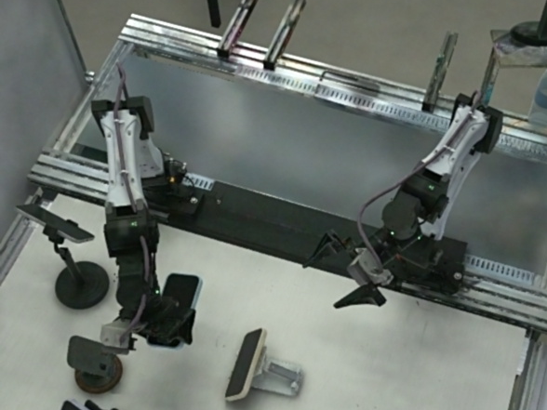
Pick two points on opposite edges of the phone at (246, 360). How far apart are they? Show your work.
Actual span ≈ 15.5 cm
Endpoints: (234, 399), (257, 328)
Apparent span = √((257 − 234)² + (399 − 328)²) = 75 px
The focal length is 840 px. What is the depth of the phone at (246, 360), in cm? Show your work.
Depth = focal length × actual span / apparent span = 840 × 15.5 / 75 = 173.6 cm
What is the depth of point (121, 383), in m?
1.70
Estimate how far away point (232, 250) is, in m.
1.85
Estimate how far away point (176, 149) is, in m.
1.98
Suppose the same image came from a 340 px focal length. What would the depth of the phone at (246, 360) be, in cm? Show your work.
Depth = focal length × actual span / apparent span = 340 × 15.5 / 75 = 70.3 cm
